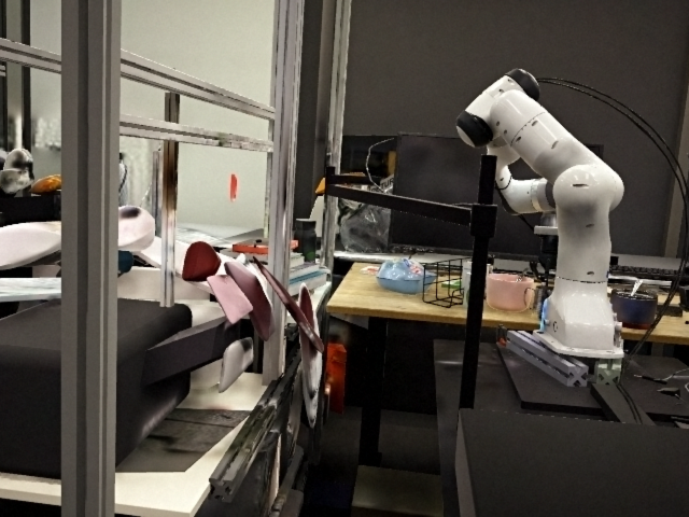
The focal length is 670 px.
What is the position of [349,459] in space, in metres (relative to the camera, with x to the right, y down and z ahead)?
(0.018, 0.771, 2.576)

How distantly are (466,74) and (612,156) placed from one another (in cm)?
88.4

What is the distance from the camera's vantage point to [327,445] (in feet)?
8.812

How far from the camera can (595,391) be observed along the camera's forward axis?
1.269 meters

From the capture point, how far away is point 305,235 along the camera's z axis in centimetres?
221.6

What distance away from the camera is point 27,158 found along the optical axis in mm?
2005

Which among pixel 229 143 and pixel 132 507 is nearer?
pixel 132 507

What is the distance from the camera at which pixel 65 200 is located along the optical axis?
621 mm

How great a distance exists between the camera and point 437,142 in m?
2.446

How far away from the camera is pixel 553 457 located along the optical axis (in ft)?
2.645

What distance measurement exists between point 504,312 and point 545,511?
1196 mm

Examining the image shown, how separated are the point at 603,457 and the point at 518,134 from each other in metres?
0.861

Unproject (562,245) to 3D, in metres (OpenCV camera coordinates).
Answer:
(0.476, -0.029, 1.471)

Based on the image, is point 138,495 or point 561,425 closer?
point 561,425

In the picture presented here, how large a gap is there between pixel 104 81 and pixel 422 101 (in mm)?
3181

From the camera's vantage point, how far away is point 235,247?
1993 mm

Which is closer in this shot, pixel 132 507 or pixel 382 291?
pixel 132 507
